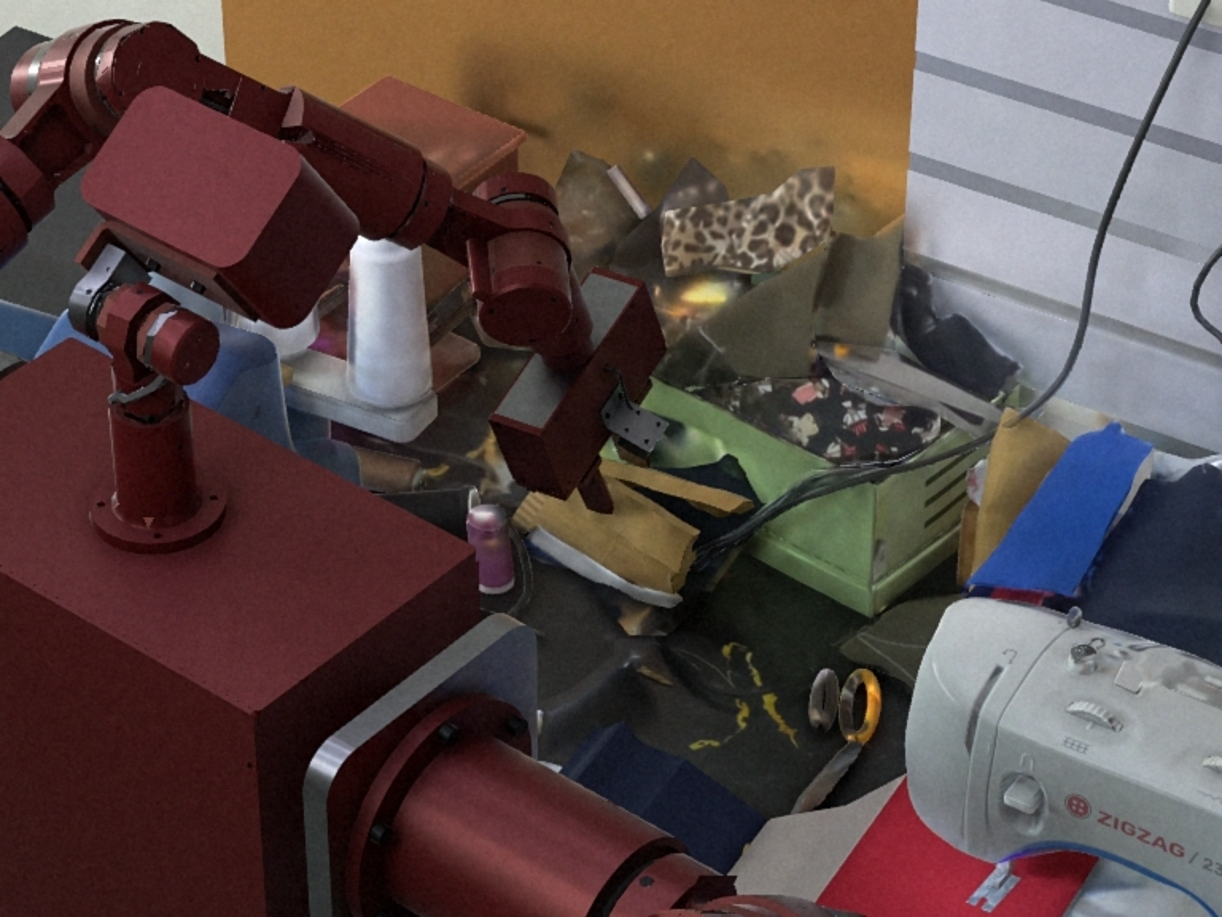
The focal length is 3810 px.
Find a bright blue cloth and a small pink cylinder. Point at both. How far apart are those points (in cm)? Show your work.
Bright blue cloth: at (1068, 538), depth ≈ 249.8 cm
Small pink cylinder: at (497, 565), depth ≈ 268.0 cm
Gap in the image plane ≈ 38.0 cm
Depth gap = 268.0 - 249.8 = 18.2 cm
Straight-line distance = sqrt(gap in the image plane^2 + depth gap^2) = sqrt(38.0^2 + 18.2^2) = 42.1 cm
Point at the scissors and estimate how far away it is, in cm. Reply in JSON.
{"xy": [845, 707], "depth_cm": 258.4}
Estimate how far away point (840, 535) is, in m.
2.657
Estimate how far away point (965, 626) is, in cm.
222.1
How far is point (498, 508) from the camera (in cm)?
268.2
